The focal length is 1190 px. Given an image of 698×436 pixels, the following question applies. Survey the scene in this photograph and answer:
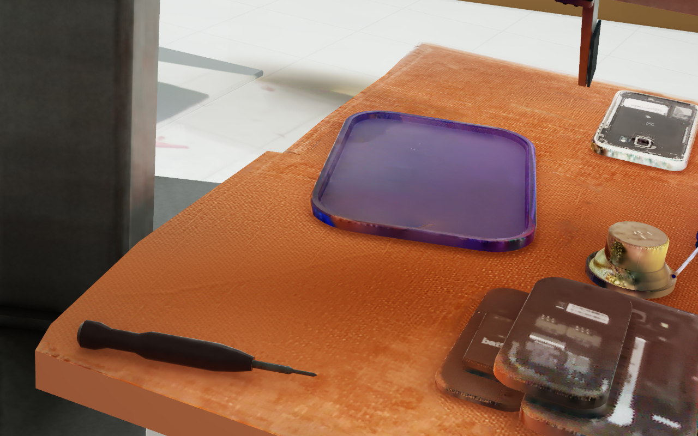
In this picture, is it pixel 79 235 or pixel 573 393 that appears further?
pixel 79 235

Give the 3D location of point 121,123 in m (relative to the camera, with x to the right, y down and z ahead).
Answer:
(-0.198, -0.082, 1.031)

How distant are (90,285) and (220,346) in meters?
0.556

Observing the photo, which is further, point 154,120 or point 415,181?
point 154,120

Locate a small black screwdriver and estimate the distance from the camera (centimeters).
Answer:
(156, 348), 57.1 centimeters

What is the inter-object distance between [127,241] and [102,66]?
0.172 m

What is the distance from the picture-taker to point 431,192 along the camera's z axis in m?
0.786

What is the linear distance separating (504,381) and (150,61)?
2.088ft

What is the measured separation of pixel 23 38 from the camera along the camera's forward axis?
0.999 meters

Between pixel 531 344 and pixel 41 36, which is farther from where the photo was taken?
pixel 41 36

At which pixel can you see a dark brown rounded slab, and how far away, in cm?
(583,318), 61.1 cm

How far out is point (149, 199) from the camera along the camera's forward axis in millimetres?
1169

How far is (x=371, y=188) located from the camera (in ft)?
2.563

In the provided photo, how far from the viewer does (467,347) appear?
2.004 feet

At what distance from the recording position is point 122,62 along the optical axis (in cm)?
100.7

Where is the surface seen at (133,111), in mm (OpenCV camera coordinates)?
(-189, -93, 1045)

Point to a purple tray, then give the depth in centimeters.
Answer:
(401, 185), 79.1 centimeters

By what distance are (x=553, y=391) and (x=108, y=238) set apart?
24.30 inches

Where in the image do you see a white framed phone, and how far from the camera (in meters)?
(626,133), 0.910 meters

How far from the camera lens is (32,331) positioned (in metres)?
1.100

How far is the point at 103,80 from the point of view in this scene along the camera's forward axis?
1011mm

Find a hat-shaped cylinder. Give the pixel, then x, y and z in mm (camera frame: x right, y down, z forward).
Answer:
[622, 260], at (159, 25, 689)
